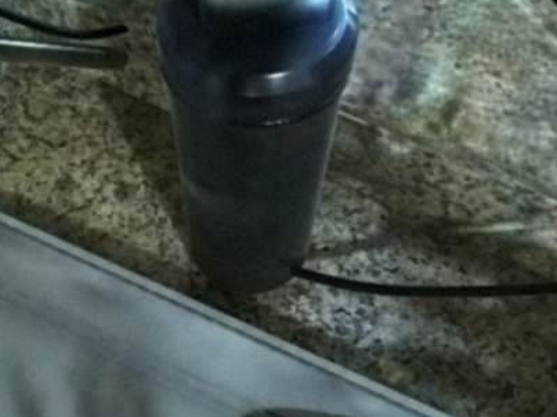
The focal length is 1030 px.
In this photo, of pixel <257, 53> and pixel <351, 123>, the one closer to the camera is pixel <257, 53>.
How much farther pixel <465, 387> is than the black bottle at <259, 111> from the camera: 13.8 centimetres.
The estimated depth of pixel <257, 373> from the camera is 50.1 centimetres.
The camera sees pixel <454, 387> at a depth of 57.3 centimetres.
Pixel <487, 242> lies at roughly 61.4 centimetres from the camera.
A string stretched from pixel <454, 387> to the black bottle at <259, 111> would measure 22.1 centimetres.
